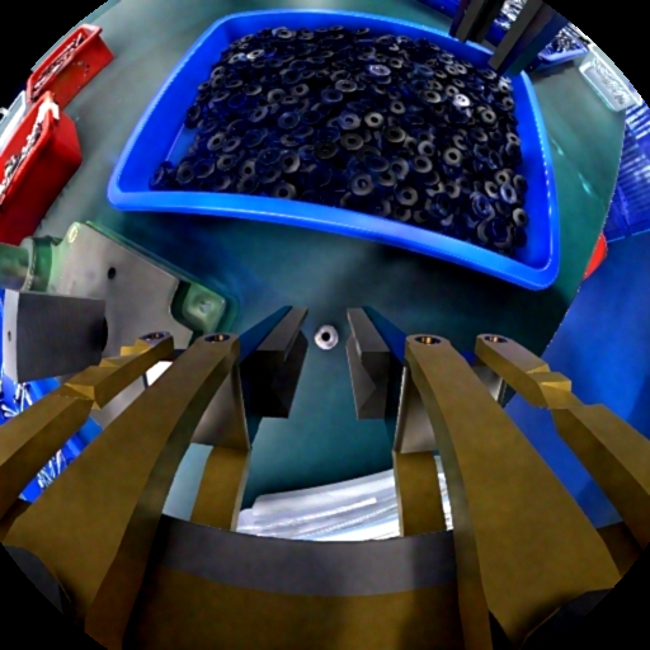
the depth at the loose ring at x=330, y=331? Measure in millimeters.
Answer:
about 158 millimeters
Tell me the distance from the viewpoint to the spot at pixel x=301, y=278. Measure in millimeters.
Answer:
about 163 millimeters
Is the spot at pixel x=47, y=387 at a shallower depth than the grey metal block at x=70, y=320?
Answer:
no
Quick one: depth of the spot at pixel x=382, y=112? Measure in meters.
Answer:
about 0.144 meters
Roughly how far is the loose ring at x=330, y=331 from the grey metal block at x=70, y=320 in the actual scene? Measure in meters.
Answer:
about 0.155 meters
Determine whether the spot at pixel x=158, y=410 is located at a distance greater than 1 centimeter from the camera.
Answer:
yes
